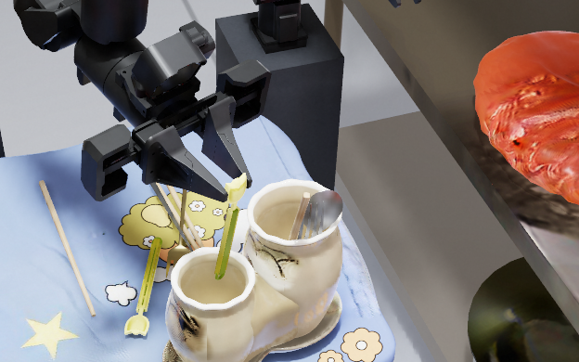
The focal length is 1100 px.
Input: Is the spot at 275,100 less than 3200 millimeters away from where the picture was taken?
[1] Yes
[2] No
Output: 1
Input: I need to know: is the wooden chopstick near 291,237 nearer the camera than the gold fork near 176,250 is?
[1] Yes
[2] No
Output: 1
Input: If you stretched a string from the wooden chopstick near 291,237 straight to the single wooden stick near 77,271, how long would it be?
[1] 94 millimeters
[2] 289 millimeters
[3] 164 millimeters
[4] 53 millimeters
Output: 2
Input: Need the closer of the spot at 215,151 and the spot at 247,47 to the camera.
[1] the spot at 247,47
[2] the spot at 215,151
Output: 2
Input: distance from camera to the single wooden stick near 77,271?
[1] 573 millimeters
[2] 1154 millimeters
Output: 2
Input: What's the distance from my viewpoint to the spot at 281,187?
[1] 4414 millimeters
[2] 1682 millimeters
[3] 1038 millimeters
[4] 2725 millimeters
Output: 3
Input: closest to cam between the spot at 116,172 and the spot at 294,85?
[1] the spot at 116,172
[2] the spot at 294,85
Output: 1
